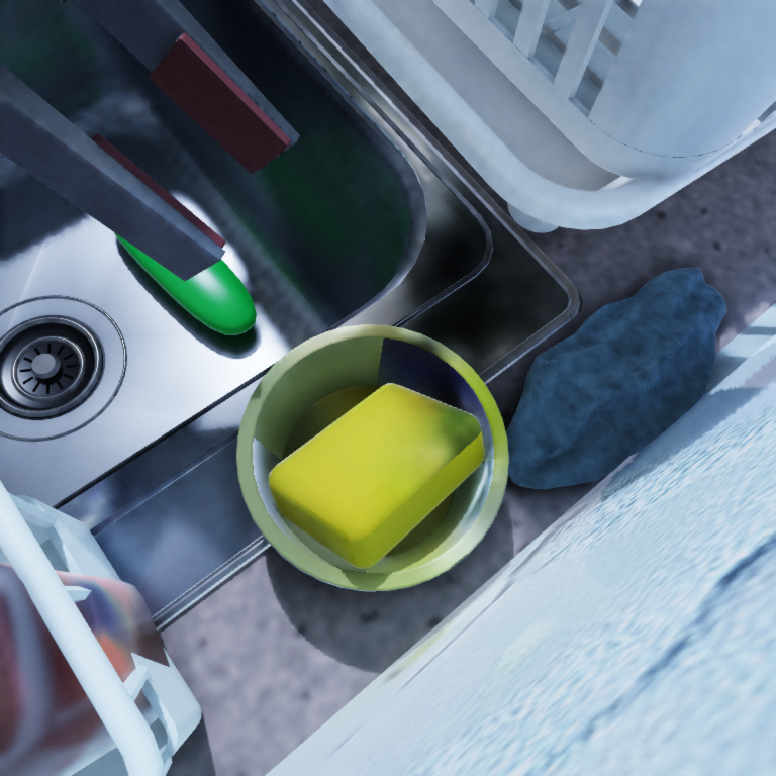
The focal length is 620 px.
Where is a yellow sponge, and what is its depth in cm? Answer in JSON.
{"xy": [324, 486], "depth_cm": 18.5}
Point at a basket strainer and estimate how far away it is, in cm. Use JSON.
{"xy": [55, 357], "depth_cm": 45.5}
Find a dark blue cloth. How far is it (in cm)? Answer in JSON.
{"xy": [582, 377], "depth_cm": 23.9}
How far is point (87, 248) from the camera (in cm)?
48.7
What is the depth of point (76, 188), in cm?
16.7
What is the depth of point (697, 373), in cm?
24.5
